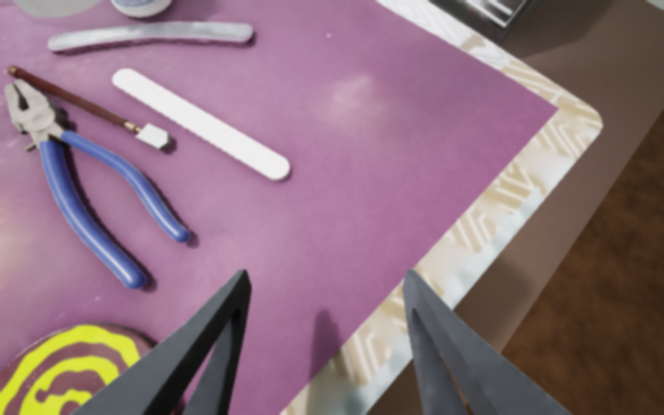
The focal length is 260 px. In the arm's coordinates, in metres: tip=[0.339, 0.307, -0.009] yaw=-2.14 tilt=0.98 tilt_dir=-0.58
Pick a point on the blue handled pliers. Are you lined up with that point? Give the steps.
Blue handled pliers: at (30, 105)
Going straight down, the gripper lands at: (326, 282)
Gap right in the picture ≈ -0.232 m
Gap up in the picture ≈ 0.131 m
Picture right, in the arm's axes = (cos(yaw), sin(yaw)) = (cos(-2.14), sin(-2.14)) = (-0.539, -0.842)
Picture up, in the arm's axes = (-sin(yaw), cos(yaw)) = (0.842, -0.539)
Move = gap right × picture right + gap up × picture up = -0.232 × (-0.539, -0.842) + 0.131 × (0.842, -0.539) = (0.235, 0.125) m
New position = tip + move = (0.339, 0.307) + (0.235, 0.125) = (0.574, 0.432) m
Length of the move = √(0.235² + 0.125²) = 0.266 m
Lined up (within 0.02 m)? 0.266 ≥ 0.02, so no
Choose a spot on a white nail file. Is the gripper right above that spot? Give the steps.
White nail file: at (235, 147)
Going straight down, the gripper lands at: (326, 282)
Gap right in the picture ≈ -0.073 m
Gap up in the picture ≈ 0.101 m
Picture right, in the arm's axes = (cos(yaw), sin(yaw)) = (cos(-2.14), sin(-2.14)) = (-0.539, -0.842)
Picture up, in the arm's axes = (-sin(yaw), cos(yaw)) = (0.842, -0.539)
Move = gap right × picture right + gap up × picture up = -0.073 × (-0.539, -0.842) + 0.101 × (0.842, -0.539) = (0.124, 0.007) m
New position = tip + move = (0.339, 0.307) + (0.124, 0.007) = (0.463, 0.314) m
Length of the move = √(0.124² + 0.007²) = 0.124 m
Lined up (within 0.02 m)? 0.124 ≥ 0.02, so no
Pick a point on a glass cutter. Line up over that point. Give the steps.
Glass cutter: at (158, 139)
Going straight down, the gripper lands at: (326, 282)
Gap right in the picture ≈ -0.130 m
Gap up in the picture ≈ 0.105 m
Picture right, in the arm's axes = (cos(yaw), sin(yaw)) = (cos(-2.14), sin(-2.14)) = (-0.539, -0.842)
Picture up, in the arm's axes = (-sin(yaw), cos(yaw)) = (0.842, -0.539)
Move = gap right × picture right + gap up × picture up = -0.130 × (-0.539, -0.842) + 0.105 × (0.842, -0.539) = (0.158, 0.053) m
New position = tip + move = (0.339, 0.307) + (0.158, 0.053) = (0.497, 0.360) m
Length of the move = √(0.158² + 0.053²) = 0.167 m
Already lined up (within 0.02 m)? 0.167 ≥ 0.02, so no
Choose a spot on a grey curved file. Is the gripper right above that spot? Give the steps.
Grey curved file: at (162, 29)
Going straight down, the gripper lands at: (326, 282)
Gap right in the picture ≈ -0.154 m
Gap up in the picture ≈ 0.223 m
Picture right, in the arm's axes = (cos(yaw), sin(yaw)) = (cos(-2.14), sin(-2.14)) = (-0.539, -0.842)
Picture up, in the arm's axes = (-sin(yaw), cos(yaw)) = (0.842, -0.539)
Move = gap right × picture right + gap up × picture up = -0.154 × (-0.539, -0.842) + 0.223 × (0.842, -0.539) = (0.271, 0.009) m
New position = tip + move = (0.339, 0.307) + (0.271, 0.009) = (0.610, 0.316) m
Length of the move = √(0.271² + 0.009²) = 0.271 m
Lined up (within 0.02 m)? 0.271 ≥ 0.02, so no
